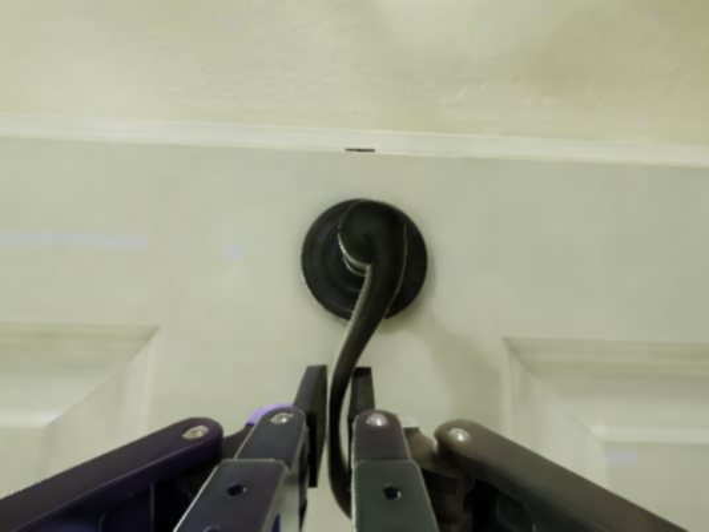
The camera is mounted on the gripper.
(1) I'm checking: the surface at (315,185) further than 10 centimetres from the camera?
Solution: yes
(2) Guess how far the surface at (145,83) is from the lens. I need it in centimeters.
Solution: 31.9 centimetres
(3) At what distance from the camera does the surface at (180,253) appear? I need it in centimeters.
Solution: 17.9 centimetres
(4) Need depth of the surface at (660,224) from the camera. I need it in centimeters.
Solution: 18.6 centimetres
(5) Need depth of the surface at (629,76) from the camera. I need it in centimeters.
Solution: 33.2 centimetres
